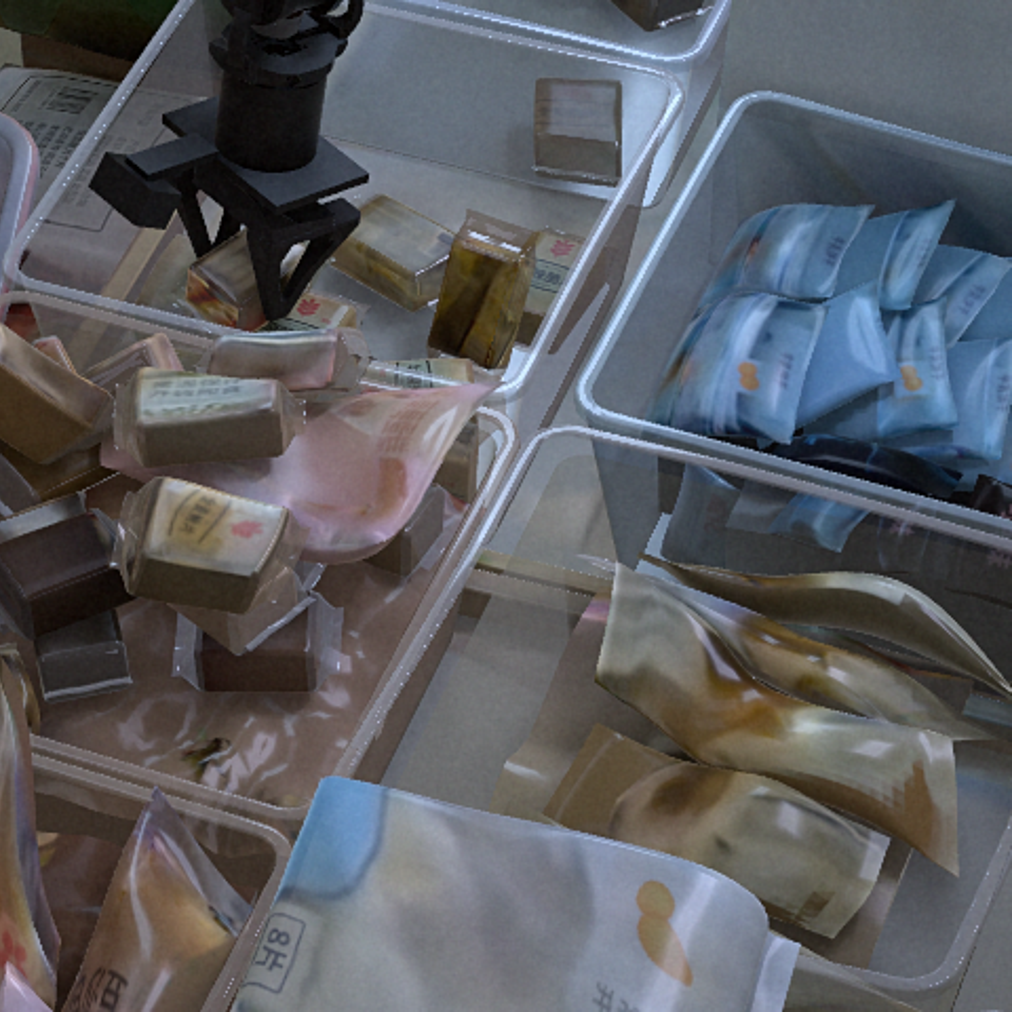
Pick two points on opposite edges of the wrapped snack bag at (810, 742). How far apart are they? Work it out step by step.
True span ~ 20.0 cm
Endpoints: (605, 634), (956, 820)
Apparent span = sqrt((956 - 605)**2 + (820 - 634)**2) = 397 px
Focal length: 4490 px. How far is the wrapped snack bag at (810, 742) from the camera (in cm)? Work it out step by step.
Distance = focal length * true span / apparent span = 4490 * 20.0 / 397 = 226.2 cm
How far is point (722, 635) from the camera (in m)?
2.26
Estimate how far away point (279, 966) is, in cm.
200.3
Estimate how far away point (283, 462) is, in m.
2.27
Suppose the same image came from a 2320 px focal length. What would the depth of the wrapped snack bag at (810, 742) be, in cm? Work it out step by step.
Distance = focal length * true span / apparent span = 2320 * 20.0 / 397 = 116.9 cm
